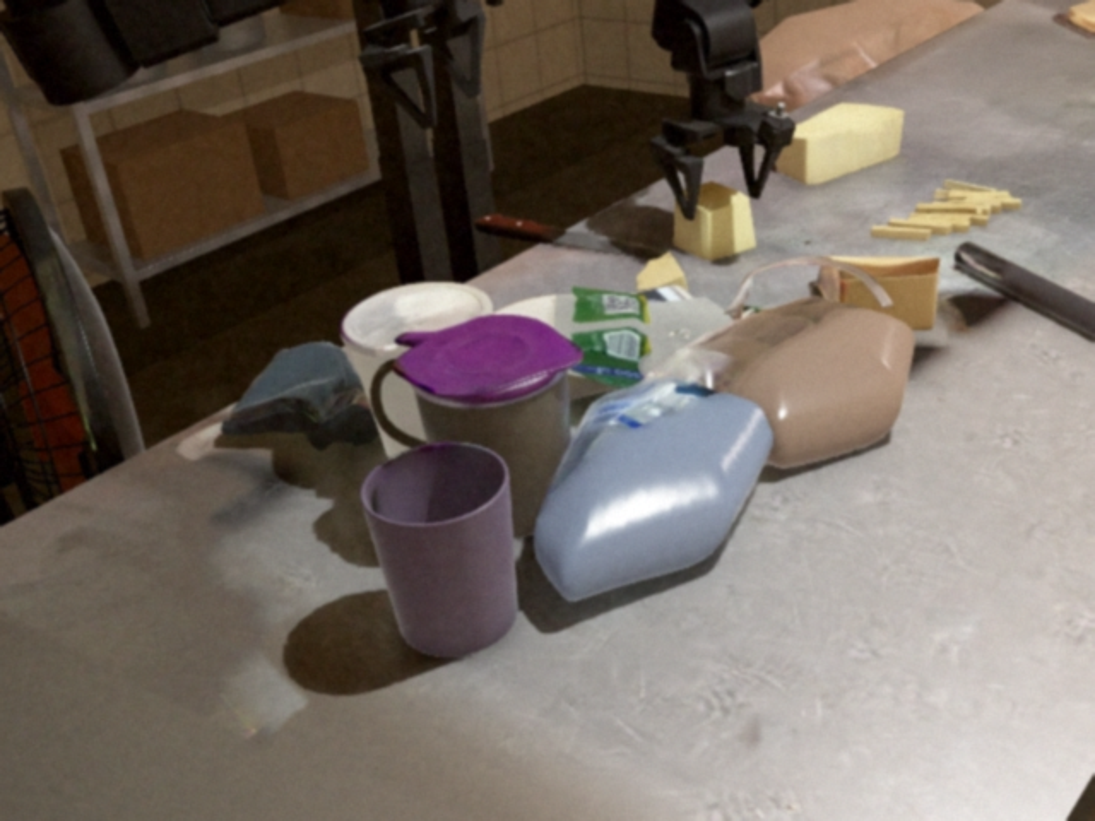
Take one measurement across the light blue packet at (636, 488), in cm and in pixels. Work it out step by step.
Actual size: about 12.7 cm
Edges: (564, 452), (725, 533)
Size in pixels = sqrt((725 - 564)^2 + (533 - 452)^2) = 180 px
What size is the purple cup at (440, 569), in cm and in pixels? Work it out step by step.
Actual size: about 13.7 cm
Edges: (432, 444), (446, 656)
Size in pixels = sqrt((446 - 432)^2 + (656 - 444)^2) = 212 px
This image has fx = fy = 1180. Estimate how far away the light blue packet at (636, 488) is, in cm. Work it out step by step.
Depth = focal length * actual size / size in pixels = 1180 * 12.7 / 180 = 83.3 cm
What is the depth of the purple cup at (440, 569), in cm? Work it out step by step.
Depth = focal length * actual size / size in pixels = 1180 * 13.7 / 212 = 76.3 cm
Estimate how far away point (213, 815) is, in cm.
66.6
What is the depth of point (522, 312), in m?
1.105
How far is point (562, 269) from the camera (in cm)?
127.9
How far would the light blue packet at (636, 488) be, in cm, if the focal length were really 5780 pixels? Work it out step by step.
Depth = focal length * actual size / size in pixels = 5780 * 12.7 / 180 = 407.8 cm
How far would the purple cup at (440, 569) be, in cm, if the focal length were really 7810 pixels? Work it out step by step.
Depth = focal length * actual size / size in pixels = 7810 * 13.7 / 212 = 504.7 cm
